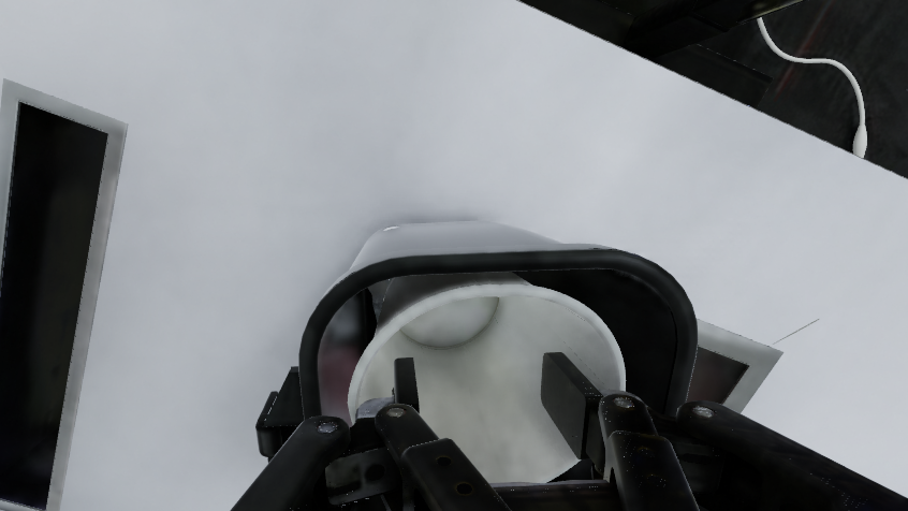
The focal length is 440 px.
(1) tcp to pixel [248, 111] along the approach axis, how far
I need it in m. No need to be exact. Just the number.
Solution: 0.14
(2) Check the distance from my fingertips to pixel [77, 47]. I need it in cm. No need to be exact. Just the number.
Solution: 29
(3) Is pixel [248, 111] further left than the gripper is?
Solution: Yes
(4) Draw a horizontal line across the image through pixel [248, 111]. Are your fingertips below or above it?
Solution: Below
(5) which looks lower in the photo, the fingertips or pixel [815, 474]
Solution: Pixel [815, 474]
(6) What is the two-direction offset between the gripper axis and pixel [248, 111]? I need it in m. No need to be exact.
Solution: left by 0.12, up by 0.11
